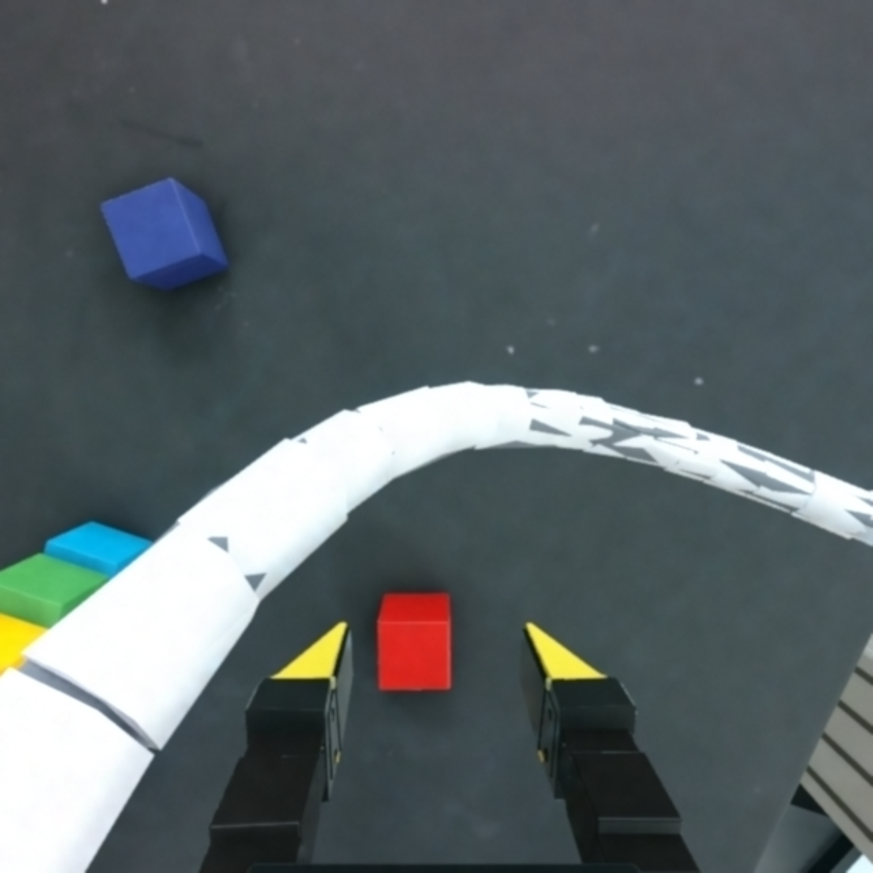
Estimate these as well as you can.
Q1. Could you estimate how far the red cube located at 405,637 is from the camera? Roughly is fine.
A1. Its depth is about 23 cm.

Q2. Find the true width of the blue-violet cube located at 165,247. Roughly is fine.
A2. Something like 4 cm.

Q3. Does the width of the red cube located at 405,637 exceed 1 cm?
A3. yes

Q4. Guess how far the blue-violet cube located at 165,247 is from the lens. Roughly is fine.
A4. That's 21 cm.

